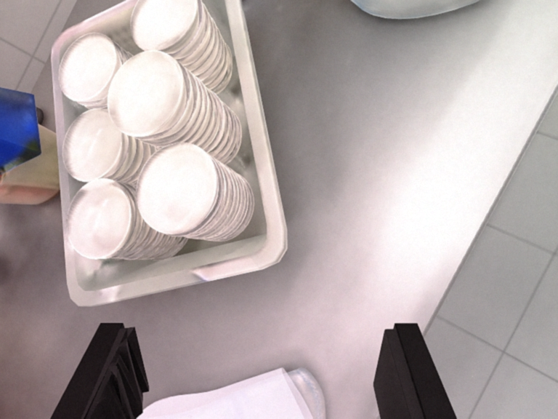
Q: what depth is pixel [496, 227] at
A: 1.129 meters
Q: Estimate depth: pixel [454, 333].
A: 1.124 meters
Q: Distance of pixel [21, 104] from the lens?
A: 0.441 meters
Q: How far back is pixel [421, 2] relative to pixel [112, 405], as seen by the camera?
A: 0.283 meters
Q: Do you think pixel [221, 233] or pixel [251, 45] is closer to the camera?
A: pixel [221, 233]
